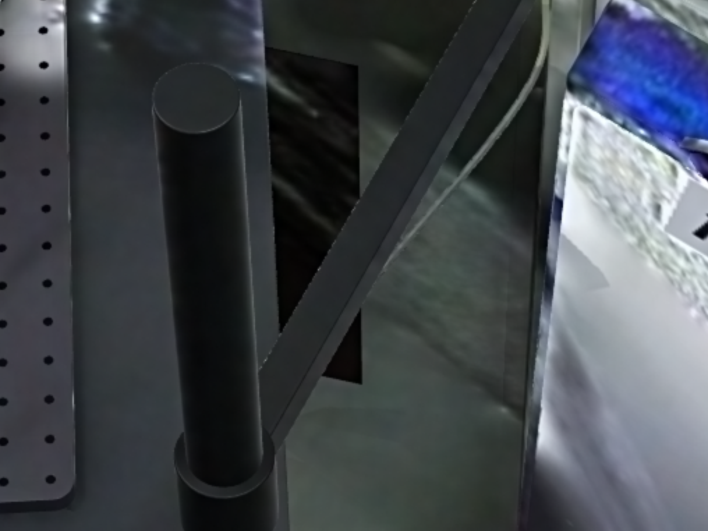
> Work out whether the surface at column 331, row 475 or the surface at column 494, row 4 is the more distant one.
The surface at column 331, row 475.
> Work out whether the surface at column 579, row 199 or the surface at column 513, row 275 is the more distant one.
The surface at column 513, row 275.
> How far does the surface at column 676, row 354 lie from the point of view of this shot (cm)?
225 cm.
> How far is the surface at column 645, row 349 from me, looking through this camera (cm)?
226 cm.
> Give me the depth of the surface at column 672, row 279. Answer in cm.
221 cm.
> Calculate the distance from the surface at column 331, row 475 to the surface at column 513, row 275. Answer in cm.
37 cm.
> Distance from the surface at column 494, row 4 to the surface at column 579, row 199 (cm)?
55 cm.
